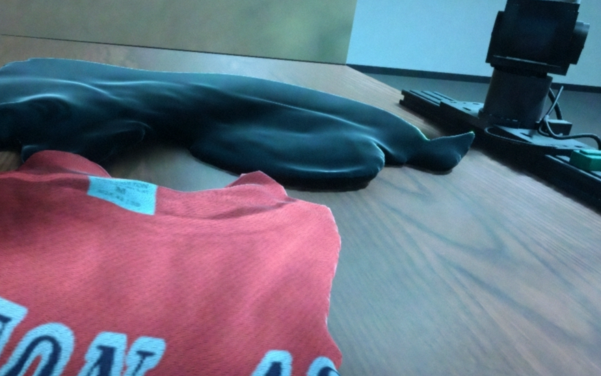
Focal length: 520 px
Along the viewing direction, how far away is the black crumpled garment at (62,103)?
0.432 m

What distance separates pixel (412,337) from the black crumpled garment at (62,103)?
0.341 m

which is deeper pixel (15,365) or pixel (596,317)
pixel (596,317)

Is the gap between the camera and pixel (546,17) smaller than 0.2 m?
nope

What depth does the camera see pixel (291,321) at?
0.185 m

In terms of depth, which comes first from the camera: pixel (342,207) or pixel (69,367)?
pixel (69,367)

